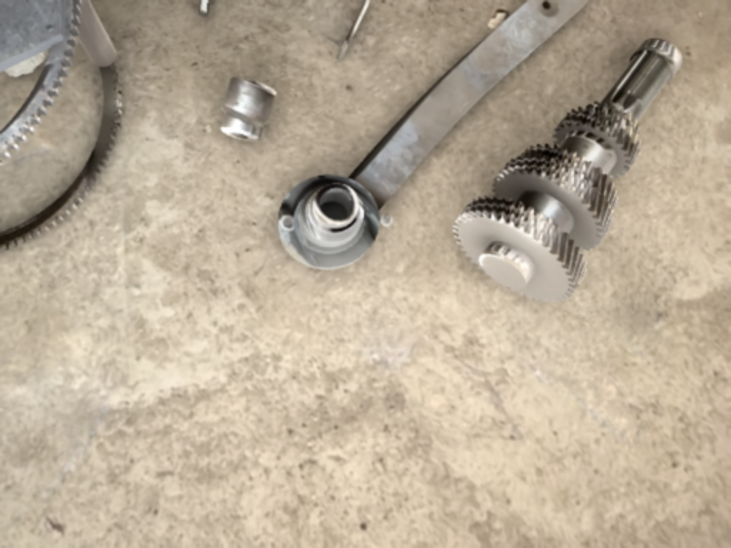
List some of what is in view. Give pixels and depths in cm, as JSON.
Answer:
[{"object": "steel bearing hub", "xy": [340, 213], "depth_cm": 103.6}, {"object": "leaf spring bar", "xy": [400, 141], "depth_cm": 112.0}, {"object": "steel gear cluster shaft", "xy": [528, 220], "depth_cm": 96.5}, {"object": "silver large socket", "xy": [243, 100], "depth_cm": 106.0}, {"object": "steel ring gear stand", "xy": [19, 30], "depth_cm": 82.2}]

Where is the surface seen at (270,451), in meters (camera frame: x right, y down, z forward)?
(-0.122, 0.229, 1.047)

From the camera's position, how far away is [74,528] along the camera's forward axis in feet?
3.292

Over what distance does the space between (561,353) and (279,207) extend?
0.435 m

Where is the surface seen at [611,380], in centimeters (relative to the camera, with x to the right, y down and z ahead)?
(33.9, 14.6, 111.8)

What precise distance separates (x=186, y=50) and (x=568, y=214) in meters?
0.566

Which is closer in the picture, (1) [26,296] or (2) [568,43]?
(1) [26,296]

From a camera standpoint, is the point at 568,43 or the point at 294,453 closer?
the point at 294,453

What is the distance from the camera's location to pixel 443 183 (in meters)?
1.137

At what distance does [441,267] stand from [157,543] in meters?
0.511

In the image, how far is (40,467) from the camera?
3.316ft

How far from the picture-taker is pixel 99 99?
1.099m

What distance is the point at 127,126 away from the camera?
1097mm

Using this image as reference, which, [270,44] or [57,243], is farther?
[270,44]

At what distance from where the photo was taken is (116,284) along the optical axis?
1060mm

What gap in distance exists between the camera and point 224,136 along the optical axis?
3.645 ft

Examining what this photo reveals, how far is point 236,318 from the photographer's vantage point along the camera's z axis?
42.15 inches

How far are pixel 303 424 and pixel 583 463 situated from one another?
0.380m
